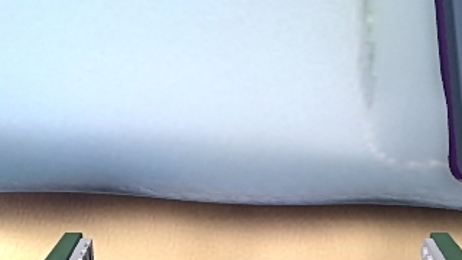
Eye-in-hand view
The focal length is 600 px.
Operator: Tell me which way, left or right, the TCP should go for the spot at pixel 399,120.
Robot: Going by the photo, right.
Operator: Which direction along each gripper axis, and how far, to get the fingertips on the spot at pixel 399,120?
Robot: Move 2.4 in to the right, 0.5 in up and 3.3 in forward.
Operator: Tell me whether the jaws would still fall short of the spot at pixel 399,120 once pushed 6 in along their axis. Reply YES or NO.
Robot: NO
